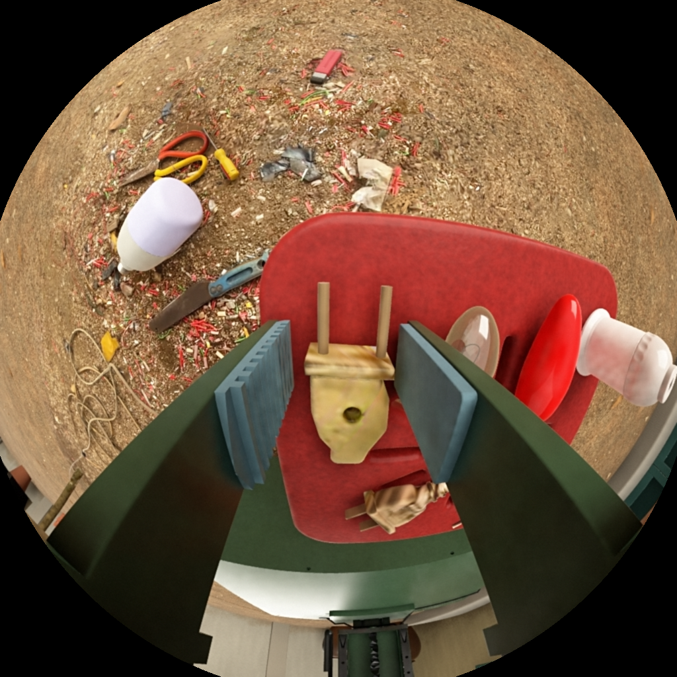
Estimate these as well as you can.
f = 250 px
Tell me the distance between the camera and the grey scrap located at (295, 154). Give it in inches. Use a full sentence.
Seen from the camera, the grey scrap located at (295, 154) lies at a depth of 10.5 in.
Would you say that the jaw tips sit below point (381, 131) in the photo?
Yes.
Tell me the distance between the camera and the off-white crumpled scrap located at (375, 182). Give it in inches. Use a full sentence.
Seen from the camera, the off-white crumpled scrap located at (375, 182) lies at a depth of 11.2 in.
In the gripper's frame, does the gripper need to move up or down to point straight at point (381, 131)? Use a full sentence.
In the tool frame, the vertical direction toward point (381, 131) is up.
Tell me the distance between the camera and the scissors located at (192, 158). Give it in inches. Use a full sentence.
Seen from the camera, the scissors located at (192, 158) lie at a depth of 10.0 in.
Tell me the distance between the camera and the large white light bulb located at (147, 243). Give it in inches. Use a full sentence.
Seen from the camera, the large white light bulb located at (147, 243) lies at a depth of 8.9 in.
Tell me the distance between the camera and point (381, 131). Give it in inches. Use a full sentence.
Seen from the camera, point (381, 131) lies at a depth of 10.2 in.
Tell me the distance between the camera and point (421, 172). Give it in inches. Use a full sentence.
Seen from the camera, point (421, 172) lies at a depth of 11.0 in.
